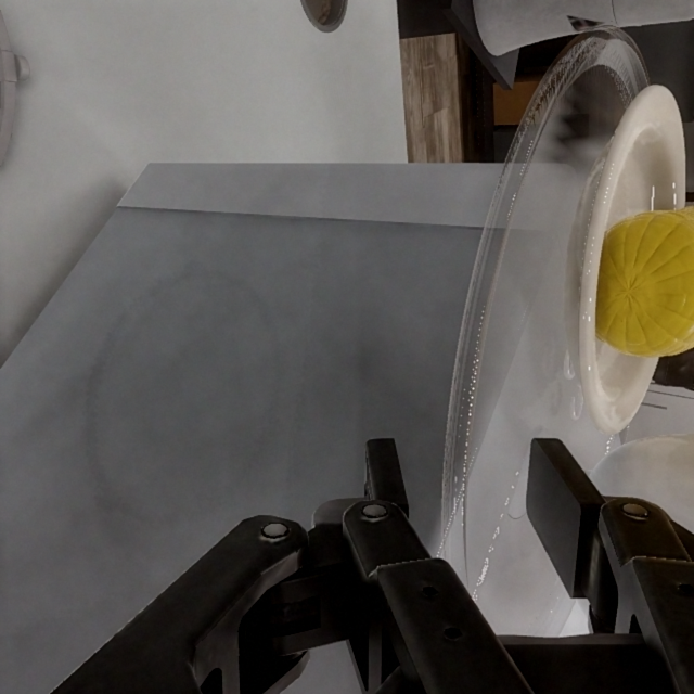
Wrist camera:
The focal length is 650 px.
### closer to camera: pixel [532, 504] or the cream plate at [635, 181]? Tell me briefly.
pixel [532, 504]

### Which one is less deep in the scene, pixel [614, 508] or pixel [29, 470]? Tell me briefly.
Pixel [614, 508], I think.

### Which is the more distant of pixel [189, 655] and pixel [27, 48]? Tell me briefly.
Pixel [27, 48] is further away.

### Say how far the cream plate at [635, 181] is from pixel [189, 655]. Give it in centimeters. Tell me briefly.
Straight line: 26.5 cm.

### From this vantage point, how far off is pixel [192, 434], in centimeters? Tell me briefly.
I'd estimate 24.4 cm.

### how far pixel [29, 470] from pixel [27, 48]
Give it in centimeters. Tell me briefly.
About 20.9 cm apart.

